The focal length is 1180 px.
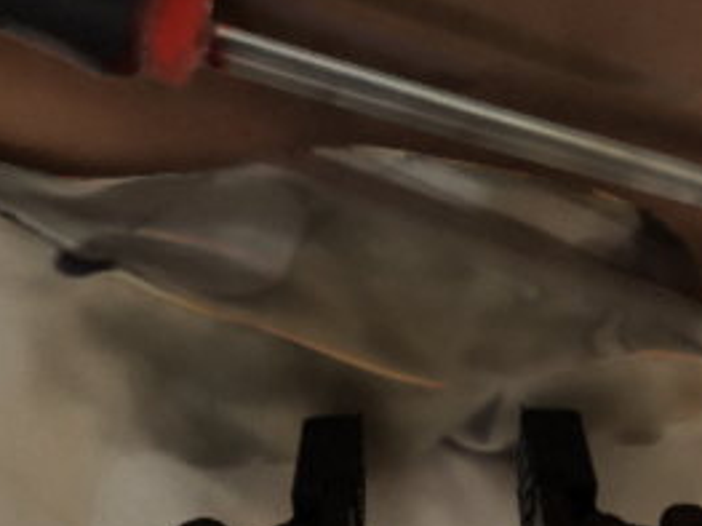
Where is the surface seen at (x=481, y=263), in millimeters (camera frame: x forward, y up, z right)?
(166, 0, 18)

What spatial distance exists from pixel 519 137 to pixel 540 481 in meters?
0.047

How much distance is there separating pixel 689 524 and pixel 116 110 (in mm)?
92

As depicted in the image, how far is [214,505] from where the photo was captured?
18.7 cm

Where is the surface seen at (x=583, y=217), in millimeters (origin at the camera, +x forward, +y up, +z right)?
(162, 6, 32)

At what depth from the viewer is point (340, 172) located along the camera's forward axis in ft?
0.523

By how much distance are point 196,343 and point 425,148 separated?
43mm

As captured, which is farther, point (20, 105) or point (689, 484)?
point (689, 484)

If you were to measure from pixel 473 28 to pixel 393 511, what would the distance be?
0.259ft

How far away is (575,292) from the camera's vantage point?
0.551 ft

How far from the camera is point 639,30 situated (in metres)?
0.151

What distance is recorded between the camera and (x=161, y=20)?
0.422 ft

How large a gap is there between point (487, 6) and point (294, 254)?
0.043 m

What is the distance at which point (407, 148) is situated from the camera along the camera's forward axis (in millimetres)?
161

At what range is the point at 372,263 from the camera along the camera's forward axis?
0.543ft

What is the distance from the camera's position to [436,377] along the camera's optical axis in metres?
0.174

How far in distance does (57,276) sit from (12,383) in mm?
20

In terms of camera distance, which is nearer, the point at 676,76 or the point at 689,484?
the point at 676,76

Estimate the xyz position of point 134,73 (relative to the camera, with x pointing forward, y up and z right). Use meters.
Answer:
(0.133, 0.021, -0.024)

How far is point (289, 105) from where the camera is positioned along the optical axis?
0.158 m
